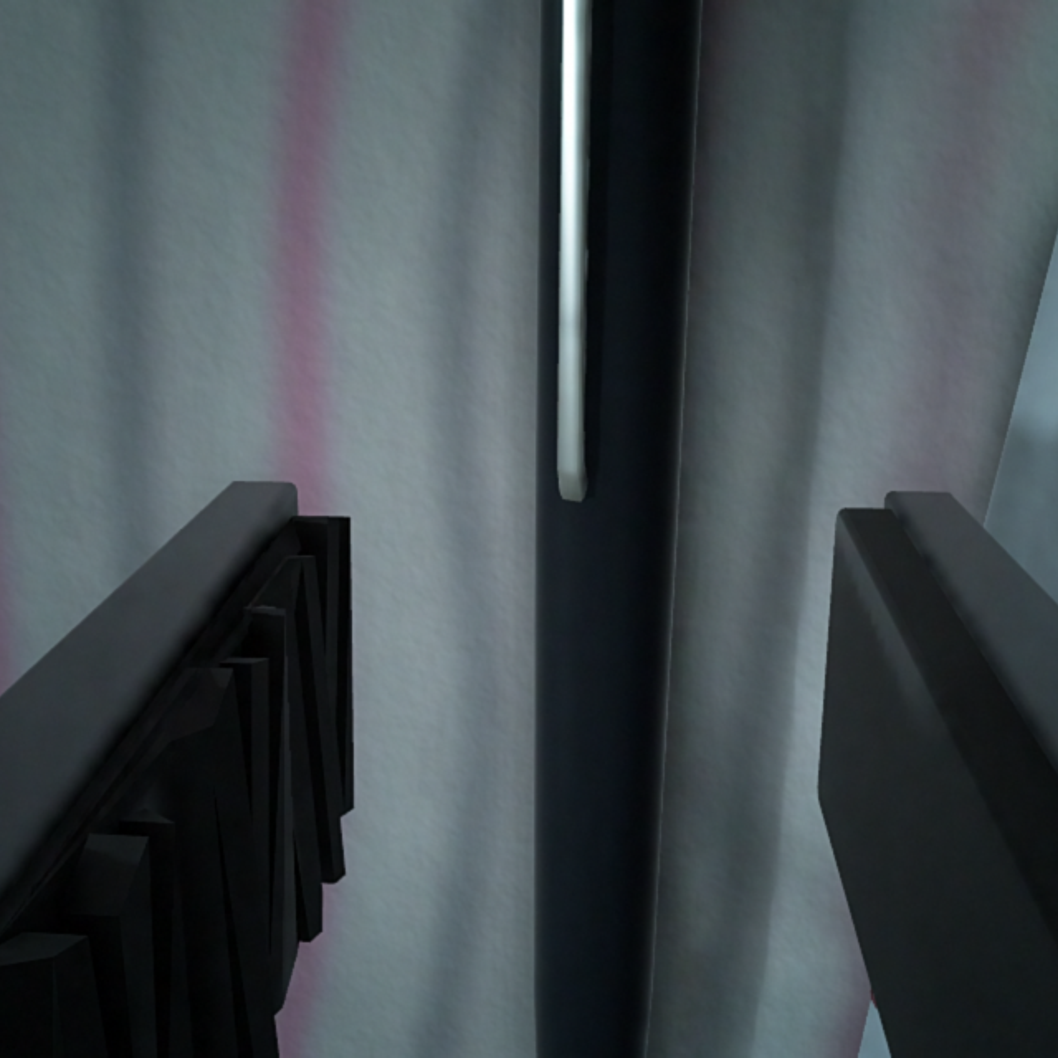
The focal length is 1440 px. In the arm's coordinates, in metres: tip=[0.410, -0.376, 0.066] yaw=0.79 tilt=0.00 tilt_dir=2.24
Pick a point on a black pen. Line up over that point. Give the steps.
Black pen: at (622, 683)
Where the gripper would land: (593, 495)
Error right in the image ≈ 0.002 m
Error up in the image ≈ -0.016 m
Image right, in the arm's axes = (cos(yaw), sin(yaw)) = (cos(0.79), sin(0.79)) = (0.704, 0.710)
Image up, in the arm's axes = (-sin(yaw), cos(yaw)) = (-0.710, 0.704)
Move = error right × image right + error up × image up = 0.002 × (0.704, 0.710) + (-0.016) × (-0.710, 0.704) = (0.013, -0.010) m
Target = tip + move = (0.410, -0.376) + (0.013, -0.010) = (0.423, -0.386) m
Length of the move = √(0.013² + (-0.010)²) = 0.016 m
Lined up to begin with (within 0.02 m)? 0.016 < 0.02, so yes
